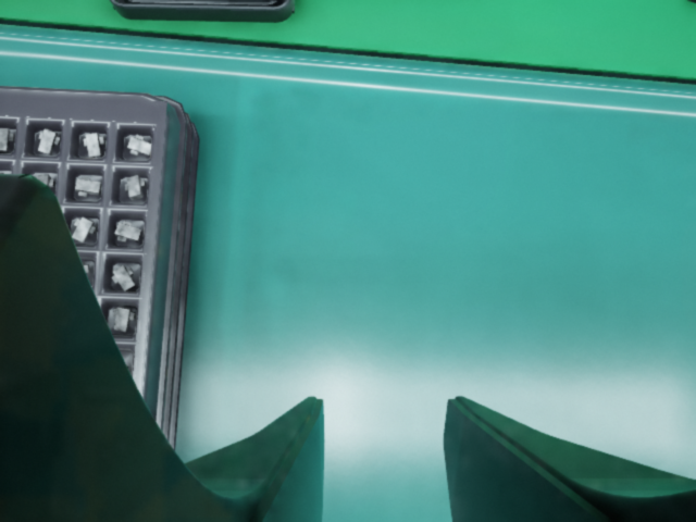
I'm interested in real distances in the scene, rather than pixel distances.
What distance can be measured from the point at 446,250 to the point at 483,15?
9.7 cm

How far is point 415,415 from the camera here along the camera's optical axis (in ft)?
0.912

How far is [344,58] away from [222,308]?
0.102 meters

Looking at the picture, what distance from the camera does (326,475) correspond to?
0.903ft

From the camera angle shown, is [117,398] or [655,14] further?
[655,14]

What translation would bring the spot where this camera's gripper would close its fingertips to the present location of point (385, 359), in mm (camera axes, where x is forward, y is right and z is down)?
(147, 7, 8)

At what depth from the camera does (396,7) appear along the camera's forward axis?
12.22 inches

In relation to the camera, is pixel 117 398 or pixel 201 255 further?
pixel 201 255

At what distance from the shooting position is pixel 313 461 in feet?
0.345

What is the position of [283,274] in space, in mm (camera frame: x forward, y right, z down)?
(285, -23, 5)

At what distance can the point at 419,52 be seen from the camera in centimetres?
30.8

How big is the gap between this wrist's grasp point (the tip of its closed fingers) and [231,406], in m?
0.154

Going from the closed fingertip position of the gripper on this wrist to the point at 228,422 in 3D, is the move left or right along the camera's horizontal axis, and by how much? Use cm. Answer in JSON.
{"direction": "left", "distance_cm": 4.8}

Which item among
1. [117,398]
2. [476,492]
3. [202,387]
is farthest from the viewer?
[202,387]

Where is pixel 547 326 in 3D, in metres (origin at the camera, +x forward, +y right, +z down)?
(0.282, 0.071, 0.023)

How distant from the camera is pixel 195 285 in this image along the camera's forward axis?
0.284m

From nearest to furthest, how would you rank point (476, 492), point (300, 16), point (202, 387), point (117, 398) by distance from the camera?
point (117, 398) → point (476, 492) → point (202, 387) → point (300, 16)

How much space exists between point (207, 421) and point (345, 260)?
0.244 feet

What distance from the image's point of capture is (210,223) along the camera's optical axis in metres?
0.287

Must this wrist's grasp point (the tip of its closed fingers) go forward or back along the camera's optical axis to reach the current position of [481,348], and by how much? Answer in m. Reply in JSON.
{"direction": "forward", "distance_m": 0.147}

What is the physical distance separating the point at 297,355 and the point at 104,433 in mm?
255

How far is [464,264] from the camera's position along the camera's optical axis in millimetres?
285

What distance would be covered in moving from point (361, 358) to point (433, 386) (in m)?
0.027

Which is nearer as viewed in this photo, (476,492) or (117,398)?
(117,398)

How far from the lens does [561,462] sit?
7.8 centimetres

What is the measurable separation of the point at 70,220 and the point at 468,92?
147mm

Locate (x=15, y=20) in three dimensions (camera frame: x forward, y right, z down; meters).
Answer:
(0.311, -0.130, -0.094)
